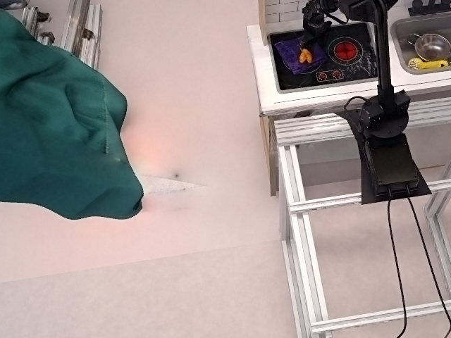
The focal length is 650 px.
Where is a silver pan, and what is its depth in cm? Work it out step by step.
Position in the image: (430, 43)
Endpoints: (432, 61), (434, 33)
Span in the image = sqrt((434 - 432)^2 + (61 - 33)^2) = 28 px
Physical span ≈ 7.7 cm
Distance from the camera = focal length * physical span / span in the image = 650 * 7.7 / 28 = 178.8 cm
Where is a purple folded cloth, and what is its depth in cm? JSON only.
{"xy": [285, 50], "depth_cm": 169.0}
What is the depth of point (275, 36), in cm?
172.4
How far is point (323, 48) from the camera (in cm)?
170.3
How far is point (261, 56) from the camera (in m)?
1.696
